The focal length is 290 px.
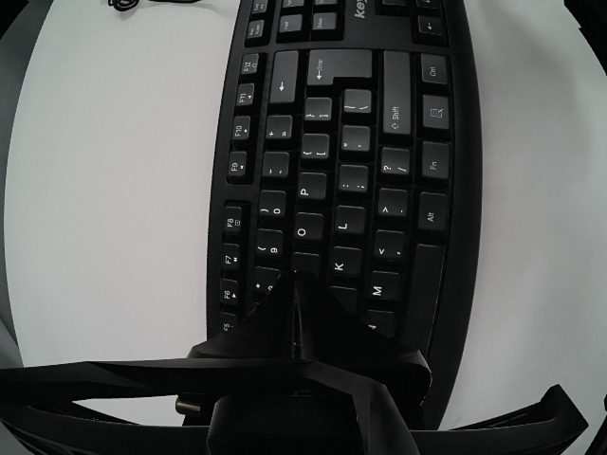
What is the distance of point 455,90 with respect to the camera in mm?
123

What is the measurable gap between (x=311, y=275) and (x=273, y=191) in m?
0.046

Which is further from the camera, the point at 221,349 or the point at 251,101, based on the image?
the point at 251,101

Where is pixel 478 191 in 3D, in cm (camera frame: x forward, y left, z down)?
(12.6, -8.7, -1.8)

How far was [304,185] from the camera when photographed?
13.7cm

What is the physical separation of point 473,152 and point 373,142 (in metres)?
0.052

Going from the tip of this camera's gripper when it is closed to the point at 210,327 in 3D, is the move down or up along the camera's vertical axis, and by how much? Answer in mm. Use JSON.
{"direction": "down", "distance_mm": 30}

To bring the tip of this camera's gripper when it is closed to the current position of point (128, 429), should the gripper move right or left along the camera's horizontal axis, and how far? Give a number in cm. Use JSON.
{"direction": "left", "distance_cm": 2.6}

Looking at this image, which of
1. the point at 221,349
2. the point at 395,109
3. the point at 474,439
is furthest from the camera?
the point at 395,109

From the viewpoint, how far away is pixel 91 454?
31mm

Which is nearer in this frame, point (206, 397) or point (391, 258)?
point (206, 397)

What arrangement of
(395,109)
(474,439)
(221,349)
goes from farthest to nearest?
(395,109)
(221,349)
(474,439)

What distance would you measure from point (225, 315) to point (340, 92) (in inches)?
5.18

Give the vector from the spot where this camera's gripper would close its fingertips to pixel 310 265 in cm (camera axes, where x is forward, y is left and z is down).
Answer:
(1.3, -0.7, -1.1)

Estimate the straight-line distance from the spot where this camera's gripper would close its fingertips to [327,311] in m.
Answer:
0.038

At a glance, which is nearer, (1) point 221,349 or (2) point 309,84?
(1) point 221,349

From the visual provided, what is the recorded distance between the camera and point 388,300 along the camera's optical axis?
0.139m

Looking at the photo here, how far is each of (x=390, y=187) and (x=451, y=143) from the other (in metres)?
0.041

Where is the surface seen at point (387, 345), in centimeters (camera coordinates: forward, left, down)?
(6.4, -2.0, 2.8)

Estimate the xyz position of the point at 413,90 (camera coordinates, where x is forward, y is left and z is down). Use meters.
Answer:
(0.129, -0.055, -0.069)

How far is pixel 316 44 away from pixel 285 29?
0.064 feet

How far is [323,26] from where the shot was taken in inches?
5.14

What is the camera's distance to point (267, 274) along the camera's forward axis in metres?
0.143

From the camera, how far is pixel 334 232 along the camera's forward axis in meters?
0.136

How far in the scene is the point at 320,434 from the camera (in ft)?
0.084

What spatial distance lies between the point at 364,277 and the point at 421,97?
93 millimetres

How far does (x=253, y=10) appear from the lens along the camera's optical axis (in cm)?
13.9
